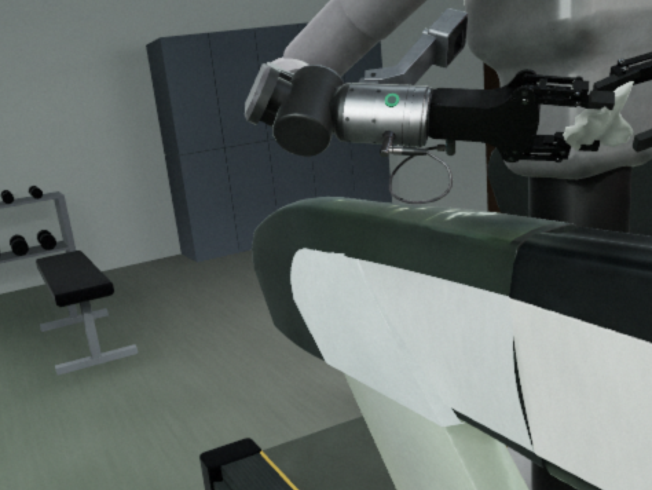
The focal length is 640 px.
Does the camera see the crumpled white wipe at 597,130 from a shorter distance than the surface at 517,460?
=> yes
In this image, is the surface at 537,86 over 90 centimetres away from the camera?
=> no
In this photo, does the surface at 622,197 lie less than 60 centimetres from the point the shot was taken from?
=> no
